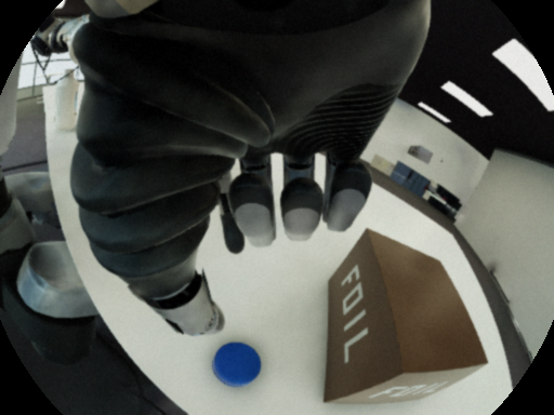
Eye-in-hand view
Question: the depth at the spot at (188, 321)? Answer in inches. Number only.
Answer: 1.9

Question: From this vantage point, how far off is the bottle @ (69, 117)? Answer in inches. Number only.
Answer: 10.1

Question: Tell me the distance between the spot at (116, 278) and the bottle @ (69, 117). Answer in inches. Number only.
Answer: 17.5

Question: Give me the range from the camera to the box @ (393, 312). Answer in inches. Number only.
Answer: 3.6

